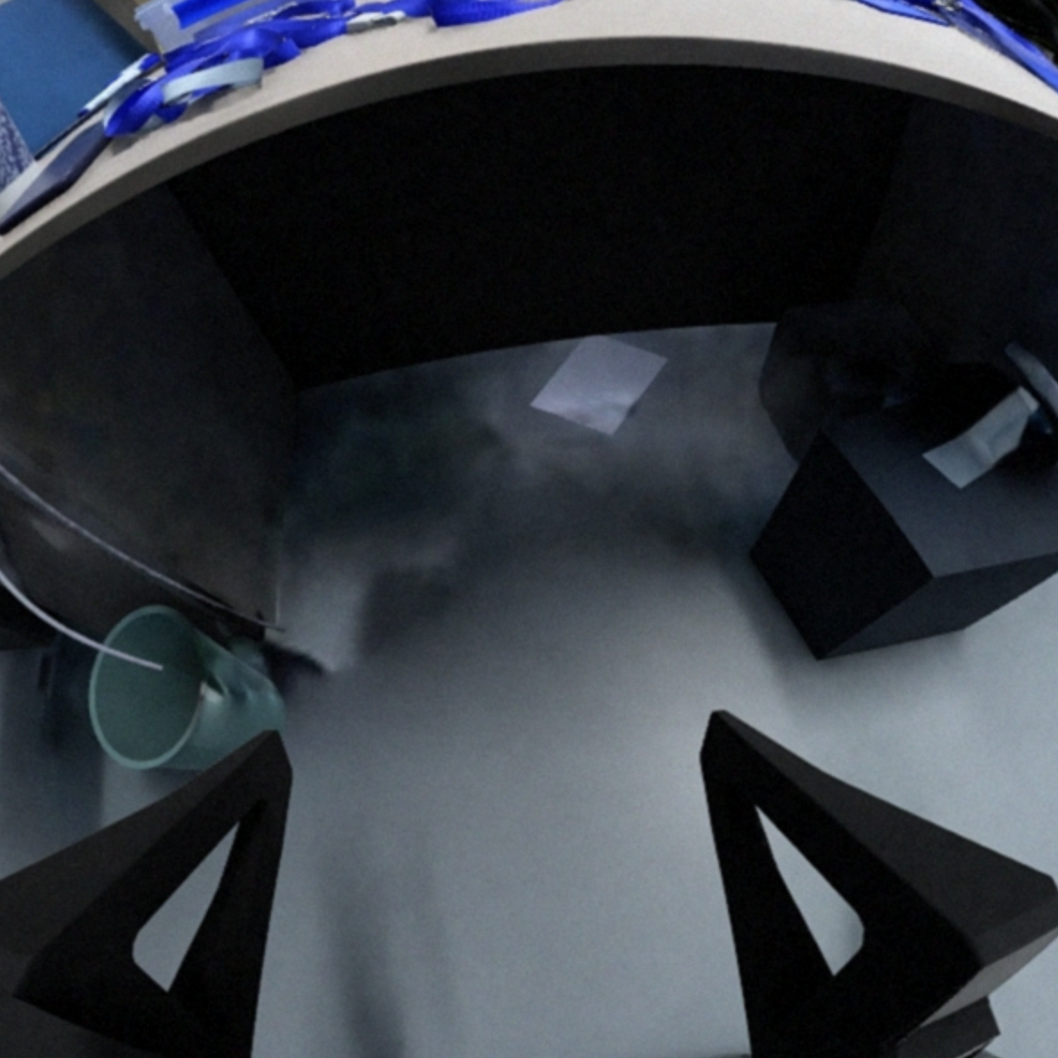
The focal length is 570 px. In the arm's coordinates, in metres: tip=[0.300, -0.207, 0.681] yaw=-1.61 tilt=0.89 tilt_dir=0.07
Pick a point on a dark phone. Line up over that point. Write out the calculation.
Dark phone: pixel (65, 171)
Going straight down, the gripper lands at: (573, 789)
Gap right in the picture ≈ -0.263 m
Gap up in the picture ≈ 0.321 m
Picture right, in the arm's axes = (cos(yaw), sin(yaw)) = (cos(-1.61), sin(-1.61)) = (-0.039, -0.999)
Picture up, in the arm's axes = (-sin(yaw), cos(yaw)) = (0.999, -0.039)
Move = gap right · picture right + gap up · picture up = -0.263 · (-0.039, -0.999) + 0.321 · (0.999, -0.039) = (0.331, 0.250) m
Goal = tip + move = (0.300, -0.207) + (0.331, 0.250) = (0.631, 0.043) m
Length of the move = √(0.331² + 0.250²) = 0.415 m
Lined up to begin with (within 0.02 m)? 0.415 ≥ 0.02, so no
